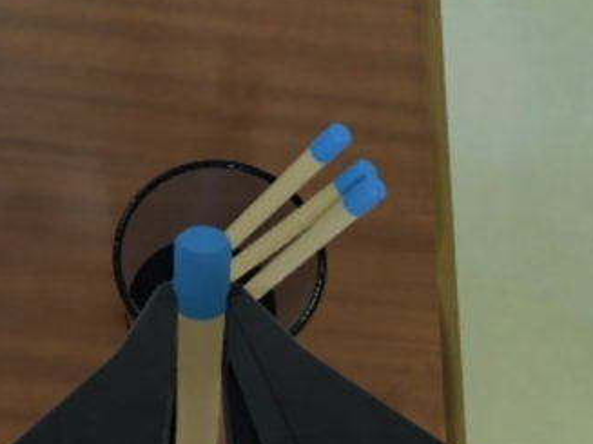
Input: Check whether the distance from the camera to point <408, 435> is below 0.14 m. (yes/no)
Output: yes
Input: How far back from the lens is the blue capped beige pen at <309, 165>?
Output: 0.251 m
Input: For the log: distance between point <231, 374> and the blue capped beige pen at <309, 165>?
Output: 0.154 m
Input: Depth of point <242, 314> from the viewer?
Output: 0.095 m
